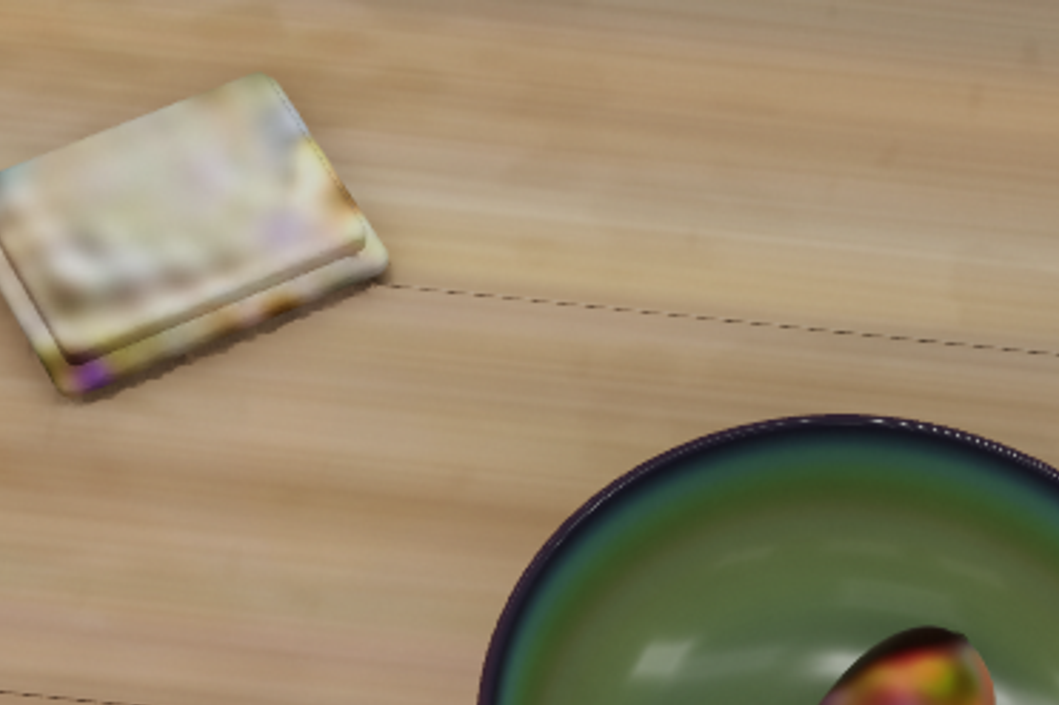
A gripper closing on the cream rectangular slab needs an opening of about 10.5cm.
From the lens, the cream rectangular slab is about 109.8cm away.
